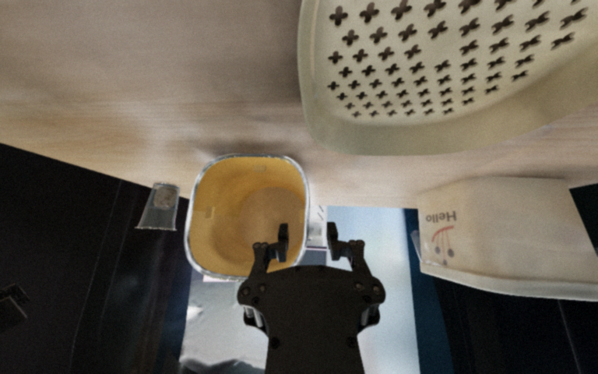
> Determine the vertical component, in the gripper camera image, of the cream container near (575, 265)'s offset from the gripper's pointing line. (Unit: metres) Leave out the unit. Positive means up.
-0.060
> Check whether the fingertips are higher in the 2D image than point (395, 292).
yes
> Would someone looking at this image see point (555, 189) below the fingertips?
no
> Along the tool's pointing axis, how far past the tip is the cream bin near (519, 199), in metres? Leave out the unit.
0.073
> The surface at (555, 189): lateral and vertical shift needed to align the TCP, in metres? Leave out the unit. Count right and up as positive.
+0.337, +0.006
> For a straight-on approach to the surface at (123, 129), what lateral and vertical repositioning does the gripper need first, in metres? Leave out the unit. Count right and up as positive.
-0.187, +0.088
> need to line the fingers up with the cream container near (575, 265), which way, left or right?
right
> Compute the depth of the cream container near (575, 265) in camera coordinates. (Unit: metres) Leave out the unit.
0.213
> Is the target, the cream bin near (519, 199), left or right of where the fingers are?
right
